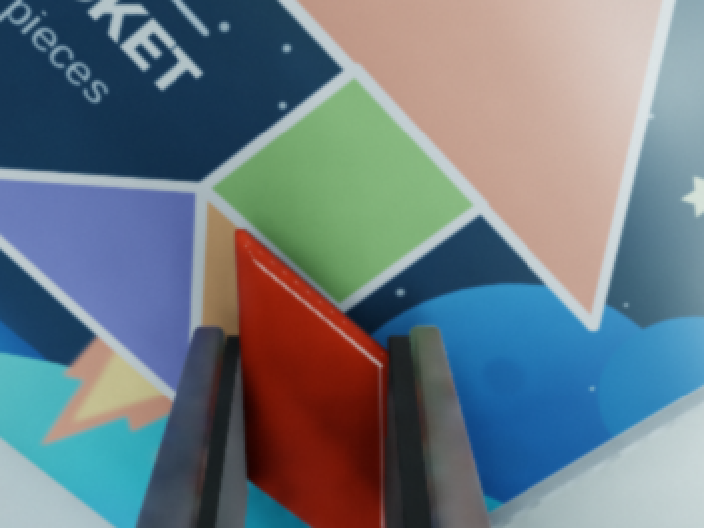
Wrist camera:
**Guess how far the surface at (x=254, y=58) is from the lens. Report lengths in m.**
0.155

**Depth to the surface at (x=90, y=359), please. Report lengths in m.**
0.180

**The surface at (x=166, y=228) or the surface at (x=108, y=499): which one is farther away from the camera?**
surface at (x=108, y=499)

